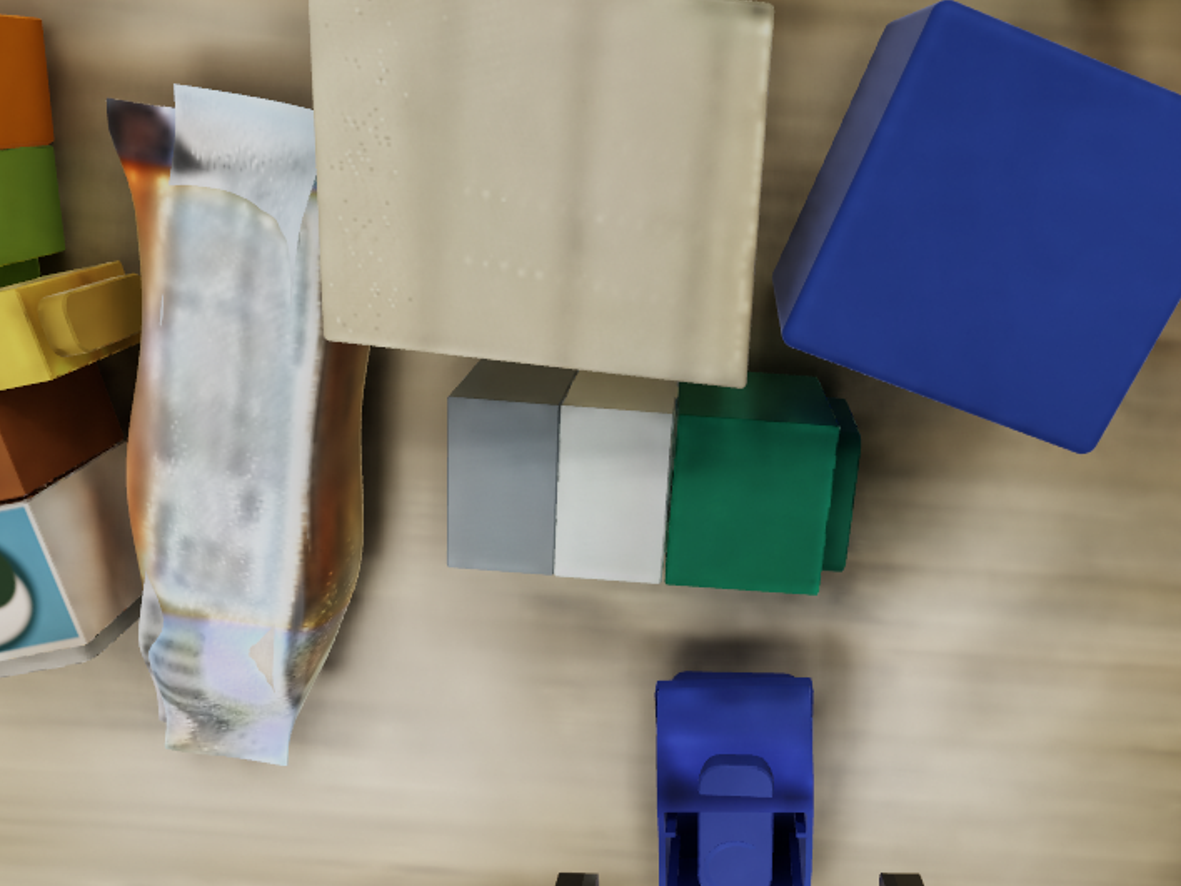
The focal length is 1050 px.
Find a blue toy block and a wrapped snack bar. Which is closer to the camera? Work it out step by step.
Blue toy block: at (1066, 211), depth ≈ 14.7 cm
Wrapped snack bar: at (232, 451), depth ≈ 18.8 cm
Compare the depths: 14.7 < 18.8
Answer: blue toy block
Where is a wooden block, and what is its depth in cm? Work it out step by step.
Pixel: (587, 120)
Opposite edges: (315, 142), (760, 193)
Size in the image = √((760 − 315)² + (193 − 142)²) = 448 px
Physical size ≈ 6.2 cm
Distance from the camera = focal length × physical size / size in the image = 1050 × 6.2 / 448 = 14.5 cm
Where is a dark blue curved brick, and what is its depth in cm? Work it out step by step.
Pixel: (748, 778)
Opposite edges: (657, 808), (814, 808)
Size in the image = 814 − 657 = 157 px
Physical size ≈ 3.1 cm
Distance from the camera = focal length × physical size / size in the image = 1050 × 3.1 / 157 = 20.7 cm
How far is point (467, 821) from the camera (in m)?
0.238
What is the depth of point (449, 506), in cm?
18.1
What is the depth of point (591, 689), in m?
0.228
